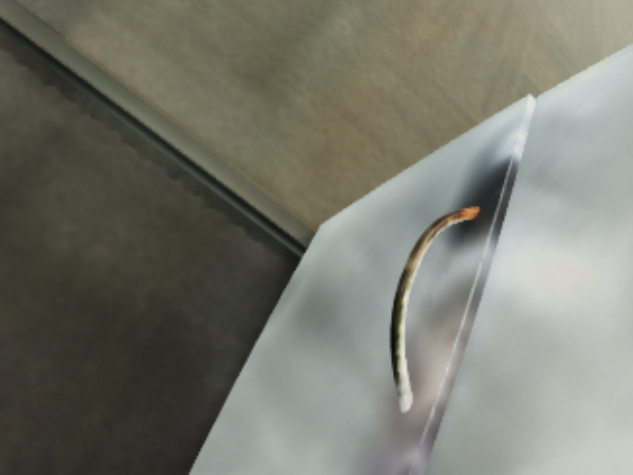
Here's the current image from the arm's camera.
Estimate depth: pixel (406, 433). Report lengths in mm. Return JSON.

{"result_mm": 239}

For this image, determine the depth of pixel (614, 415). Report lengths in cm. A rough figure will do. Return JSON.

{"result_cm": 16}

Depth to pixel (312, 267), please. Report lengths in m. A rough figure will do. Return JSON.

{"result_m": 0.54}

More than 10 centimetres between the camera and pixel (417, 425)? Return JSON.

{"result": true}

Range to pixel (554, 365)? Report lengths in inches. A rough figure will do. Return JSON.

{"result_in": 8}

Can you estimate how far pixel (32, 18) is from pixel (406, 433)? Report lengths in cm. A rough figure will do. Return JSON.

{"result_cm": 57}

